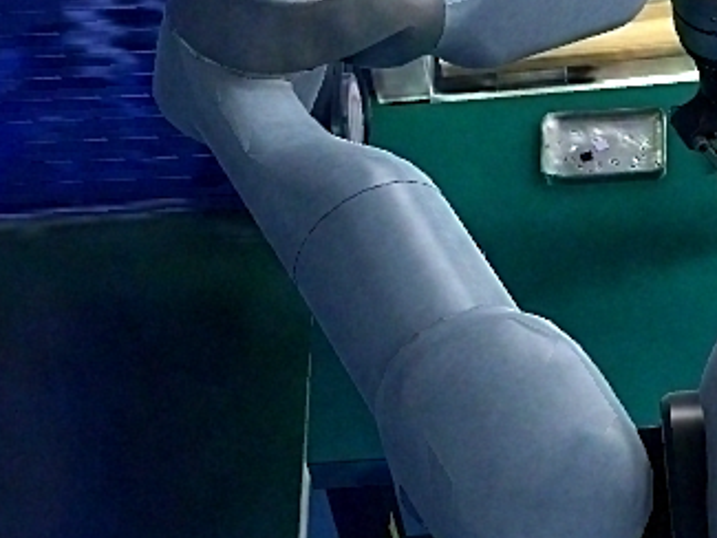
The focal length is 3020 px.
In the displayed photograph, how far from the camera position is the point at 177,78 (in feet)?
5.268

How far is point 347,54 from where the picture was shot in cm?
161.4

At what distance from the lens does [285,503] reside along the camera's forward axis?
6.617ft

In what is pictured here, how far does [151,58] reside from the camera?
2061 mm

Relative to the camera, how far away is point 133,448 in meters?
2.065

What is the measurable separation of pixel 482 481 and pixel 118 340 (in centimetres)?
79.1

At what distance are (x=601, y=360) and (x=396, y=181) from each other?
570mm

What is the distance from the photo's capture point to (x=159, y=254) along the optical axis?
217.1 centimetres

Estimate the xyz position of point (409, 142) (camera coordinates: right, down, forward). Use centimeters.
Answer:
(3.7, -9.3, 220.2)

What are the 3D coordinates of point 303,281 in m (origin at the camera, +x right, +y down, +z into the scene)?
(-0.028, 0.006, 1.517)

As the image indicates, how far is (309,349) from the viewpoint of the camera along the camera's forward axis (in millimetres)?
2097

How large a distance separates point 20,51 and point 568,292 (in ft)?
1.350

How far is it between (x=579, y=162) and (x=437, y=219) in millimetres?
673

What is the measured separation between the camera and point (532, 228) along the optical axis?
213.3 centimetres
